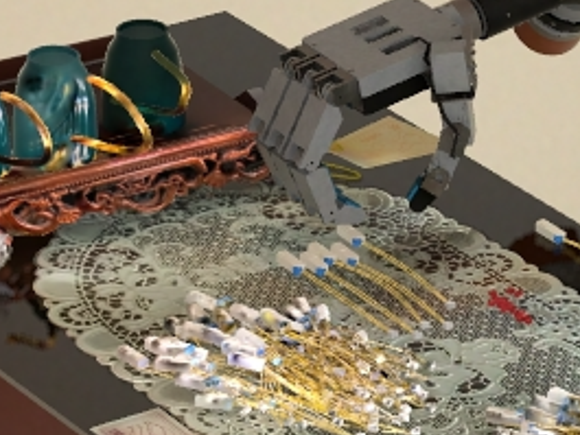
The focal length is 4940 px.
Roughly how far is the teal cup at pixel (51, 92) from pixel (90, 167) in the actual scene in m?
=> approx. 0.08m
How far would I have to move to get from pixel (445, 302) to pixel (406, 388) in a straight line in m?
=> approx. 0.17m
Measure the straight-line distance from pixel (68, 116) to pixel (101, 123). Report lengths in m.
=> approx. 0.11m
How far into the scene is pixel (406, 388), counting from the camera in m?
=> approx. 4.04m
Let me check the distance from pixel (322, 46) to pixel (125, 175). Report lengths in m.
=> approx. 0.21m
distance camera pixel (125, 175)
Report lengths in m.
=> approx. 4.33m
